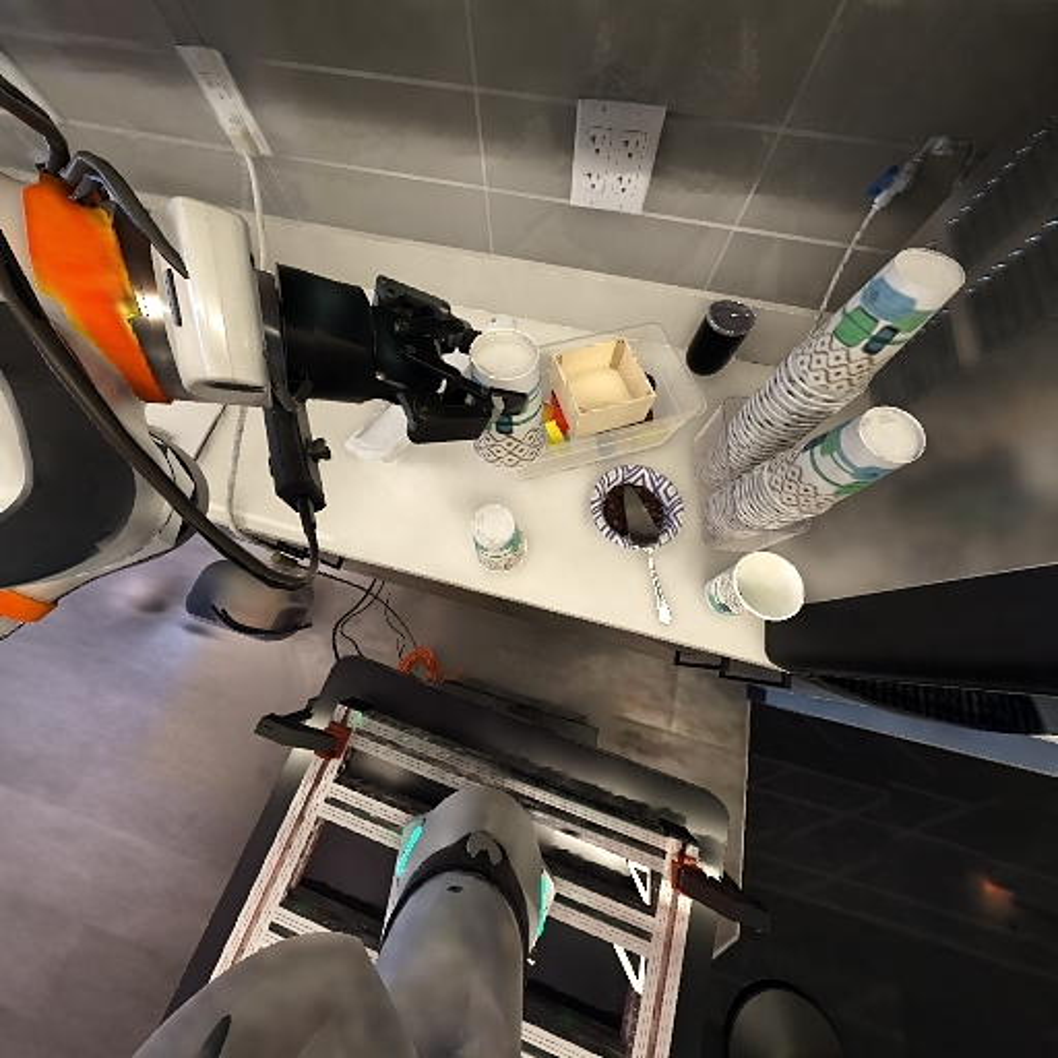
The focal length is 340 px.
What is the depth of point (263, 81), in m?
0.511
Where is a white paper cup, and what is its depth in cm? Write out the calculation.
Location: (759, 598)
Edges: (753, 552), (753, 615)
Span in pixels = 615 - 552 = 63 px
True span ~ 8.6 cm
Distance from the camera = focal length * true span / span in pixels = 340 * 8.6 / 63 = 46.4 cm
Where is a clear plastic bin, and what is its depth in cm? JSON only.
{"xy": [674, 379], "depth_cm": 57.6}
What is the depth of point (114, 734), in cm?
125.0
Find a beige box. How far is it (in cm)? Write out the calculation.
Location: (585, 399)
Edges: (556, 398), (644, 374)
Span in pixels = sqrt((644 - 556)**2 + (398 - 374)**2) = 91 px
True span ~ 14.8 cm
Distance from the camera = focal length * true span / span in pixels = 340 * 14.8 / 91 = 55.3 cm
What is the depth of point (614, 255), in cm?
60.3
